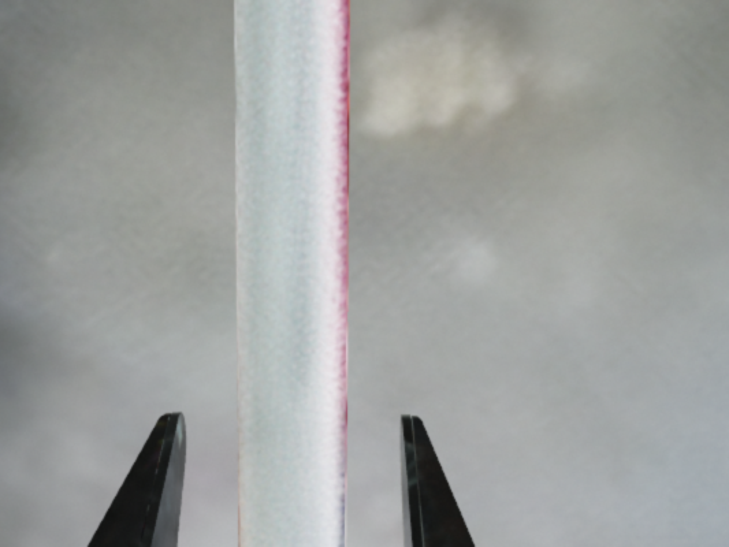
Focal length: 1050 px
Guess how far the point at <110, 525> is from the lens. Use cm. 11.3cm
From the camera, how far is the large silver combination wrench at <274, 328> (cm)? 13.0cm
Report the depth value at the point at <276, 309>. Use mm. 130mm
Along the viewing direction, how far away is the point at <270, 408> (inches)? 5.2in
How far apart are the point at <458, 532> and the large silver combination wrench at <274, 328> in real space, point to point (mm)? 34mm
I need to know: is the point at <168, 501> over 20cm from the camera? no
